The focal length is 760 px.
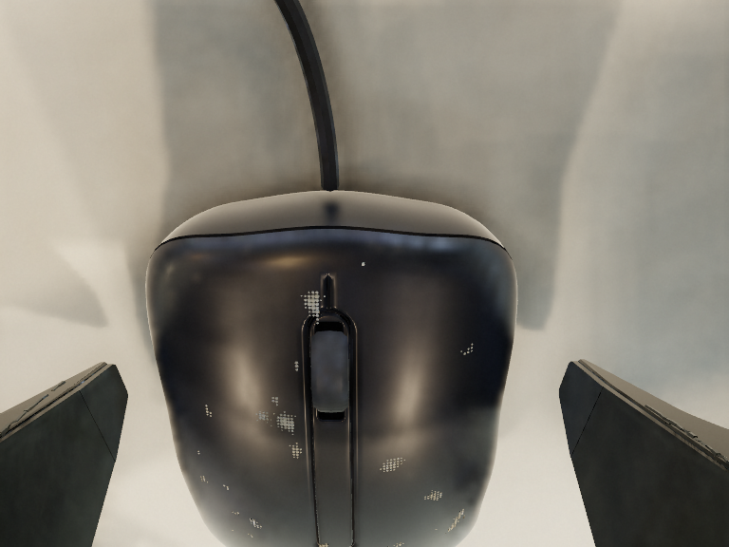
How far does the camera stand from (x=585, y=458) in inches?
5.45

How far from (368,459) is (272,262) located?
4.0cm

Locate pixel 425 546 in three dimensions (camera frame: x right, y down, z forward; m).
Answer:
(0.013, 0.056, 0.157)

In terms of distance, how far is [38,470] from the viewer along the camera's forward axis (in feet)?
0.371

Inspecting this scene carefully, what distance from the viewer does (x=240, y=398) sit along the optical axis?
12.8cm

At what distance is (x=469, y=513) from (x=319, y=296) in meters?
0.066

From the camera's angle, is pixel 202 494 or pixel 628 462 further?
pixel 202 494

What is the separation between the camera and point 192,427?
13.6 cm

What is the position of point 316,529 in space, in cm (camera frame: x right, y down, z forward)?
(-0.9, 4.8, 14.5)

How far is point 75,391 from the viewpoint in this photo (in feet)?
0.414

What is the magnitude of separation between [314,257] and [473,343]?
1.22 inches

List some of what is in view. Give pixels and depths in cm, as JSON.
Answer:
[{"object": "black cord", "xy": [321, 106], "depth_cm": 11.2}, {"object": "black computer mouse", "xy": [404, 318], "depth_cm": 12.1}]

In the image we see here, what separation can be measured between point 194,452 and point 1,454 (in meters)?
0.043

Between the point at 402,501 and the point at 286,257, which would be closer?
the point at 286,257

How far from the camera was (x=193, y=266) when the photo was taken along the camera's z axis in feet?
0.394

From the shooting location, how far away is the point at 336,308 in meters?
0.119

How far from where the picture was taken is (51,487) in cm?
11.8
